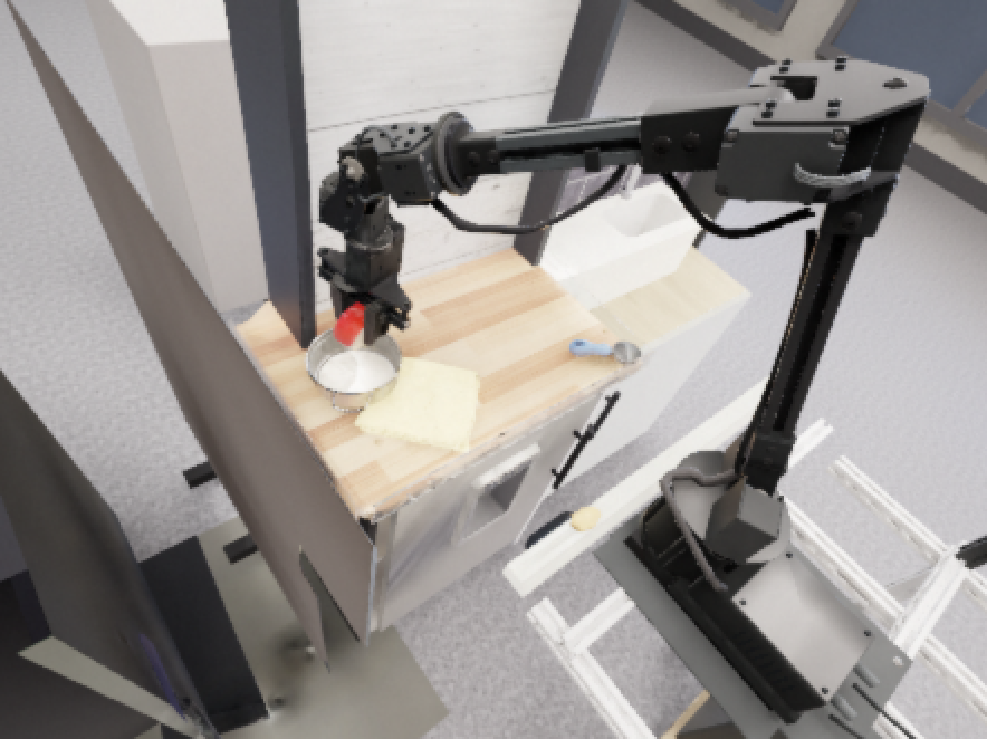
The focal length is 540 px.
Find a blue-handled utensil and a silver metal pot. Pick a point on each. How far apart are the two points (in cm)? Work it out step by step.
Blue-handled utensil: at (624, 353), depth ≈ 67.3 cm
Silver metal pot: at (356, 378), depth ≈ 56.9 cm
Difference across the image ≈ 31.2 cm
Depth difference = 67.3 - 56.9 = 10.4 cm
Straight-line distance = sqrt(difference across the image^2 + depth difference^2) = sqrt(31.2^2 + 10.4^2) = 32.9 cm
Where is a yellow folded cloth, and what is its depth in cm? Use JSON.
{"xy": [423, 396], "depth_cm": 56.9}
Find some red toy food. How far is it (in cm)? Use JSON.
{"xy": [347, 336], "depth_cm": 49.1}
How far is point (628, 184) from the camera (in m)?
0.878
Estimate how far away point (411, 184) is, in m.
0.332
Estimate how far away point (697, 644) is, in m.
0.470
